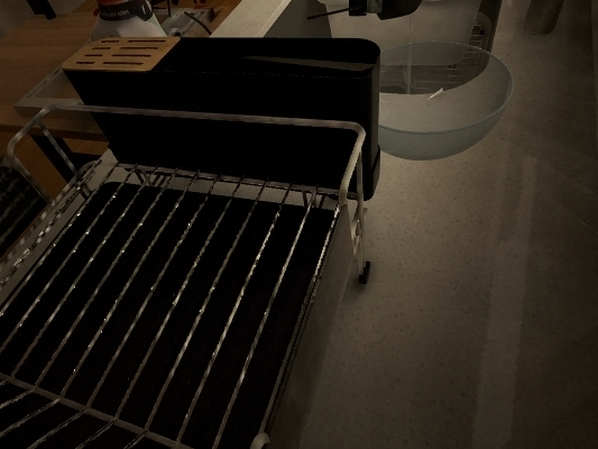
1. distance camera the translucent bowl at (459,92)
About 557 mm
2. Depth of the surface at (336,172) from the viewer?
About 383 mm
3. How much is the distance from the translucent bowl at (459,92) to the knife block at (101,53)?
About 428 mm
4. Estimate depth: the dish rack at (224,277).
About 382 mm
